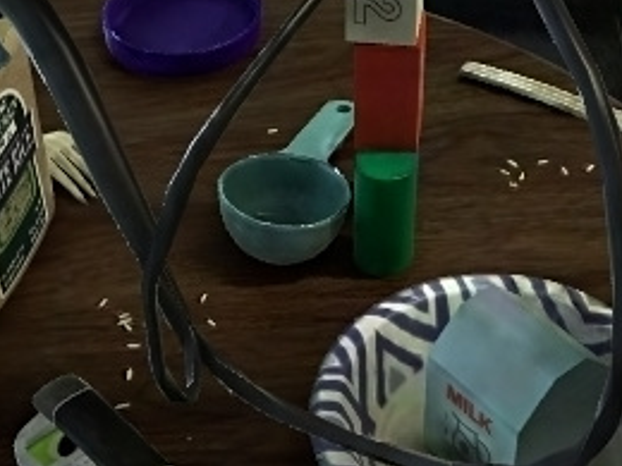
The photo places the red block seen at (381,84) at a depth of 0.623 metres.
Seen from the camera, the purple lid seen at (211,34) lies at a depth of 0.823 metres.
Measured in 3D, the distance from the red block seen at (381,84) to the teal measuring cup seen at (288,199) is 0.103 metres.
The direct distance between the green cylinder seen at (376,235) and the point at (264,285) works out to 0.060 metres.
Taking depth into account, the point at (560,166) and the purple lid seen at (211,34) are 0.223 metres apart.
The camera sees the green cylinder seen at (376,235) at a depth of 0.656 metres.
